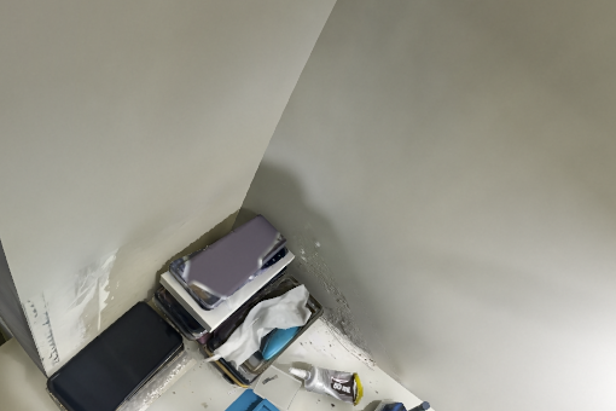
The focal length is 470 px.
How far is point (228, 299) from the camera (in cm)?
50.9
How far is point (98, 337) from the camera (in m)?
0.454
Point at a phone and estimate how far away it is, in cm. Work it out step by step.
Pixel: (230, 258)
Edge pixels: (217, 240), (250, 277)
Size in the image = sqrt((250 - 217)^2 + (277 - 240)^2) = 50 px
Real size: about 5.9 cm
Depth = focal length * real size / size in the image = 470 * 5.9 / 50 = 55.5 cm
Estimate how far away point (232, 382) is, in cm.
51.1
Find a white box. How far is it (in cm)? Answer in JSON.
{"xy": [209, 318], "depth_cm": 48.1}
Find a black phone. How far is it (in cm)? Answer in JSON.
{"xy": [81, 381], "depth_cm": 41.1}
